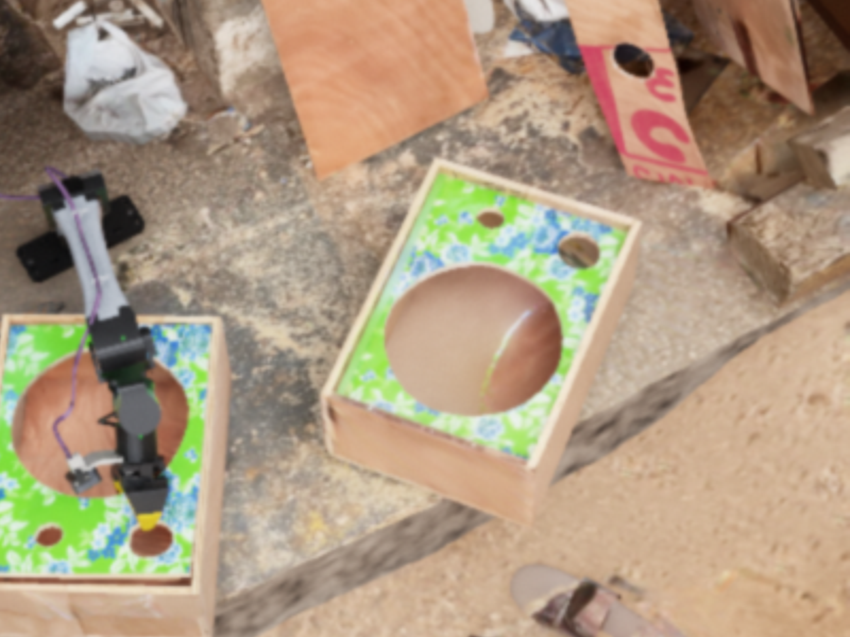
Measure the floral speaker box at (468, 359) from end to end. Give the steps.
True size ≈ 47.1 cm
Edges: (415, 486), (540, 189)
Size in pixels = √((540 - 415)² + (486 - 189)²) = 322 px
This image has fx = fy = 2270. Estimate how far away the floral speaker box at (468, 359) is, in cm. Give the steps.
Distance = focal length · true size / size in pixels = 2270 · 47.1 / 322 = 332.0 cm
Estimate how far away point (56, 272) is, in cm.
353.4
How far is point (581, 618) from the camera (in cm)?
337.3
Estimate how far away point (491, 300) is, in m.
3.431
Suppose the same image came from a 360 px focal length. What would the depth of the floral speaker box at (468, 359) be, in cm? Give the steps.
Distance = focal length · true size / size in pixels = 360 · 47.1 / 322 = 52.7 cm
